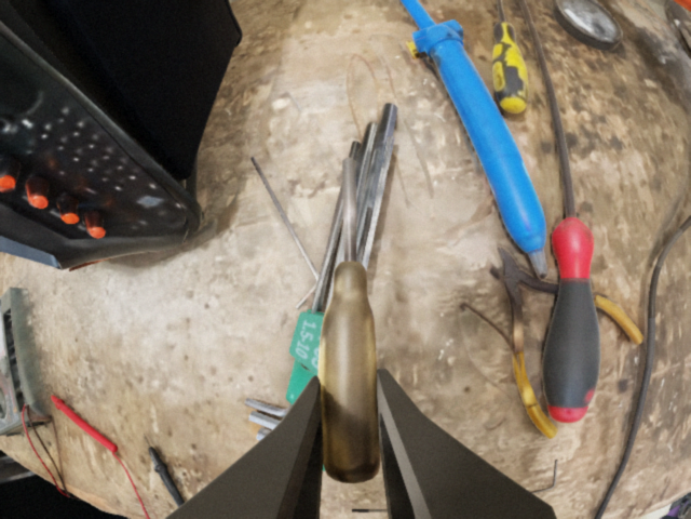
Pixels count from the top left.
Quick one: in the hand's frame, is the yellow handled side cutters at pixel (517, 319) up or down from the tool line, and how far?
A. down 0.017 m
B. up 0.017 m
A
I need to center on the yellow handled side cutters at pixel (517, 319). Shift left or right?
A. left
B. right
B
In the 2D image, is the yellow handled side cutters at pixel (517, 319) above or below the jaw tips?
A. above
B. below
A
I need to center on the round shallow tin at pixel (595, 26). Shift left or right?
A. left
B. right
B
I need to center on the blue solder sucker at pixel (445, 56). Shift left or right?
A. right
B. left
A
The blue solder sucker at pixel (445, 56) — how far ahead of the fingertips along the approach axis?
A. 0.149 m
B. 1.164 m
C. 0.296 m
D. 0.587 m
A
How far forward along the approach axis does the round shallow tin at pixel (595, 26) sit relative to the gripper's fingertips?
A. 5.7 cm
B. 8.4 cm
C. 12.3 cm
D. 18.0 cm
D
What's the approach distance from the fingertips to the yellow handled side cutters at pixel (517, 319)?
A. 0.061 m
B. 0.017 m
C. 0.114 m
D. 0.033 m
A
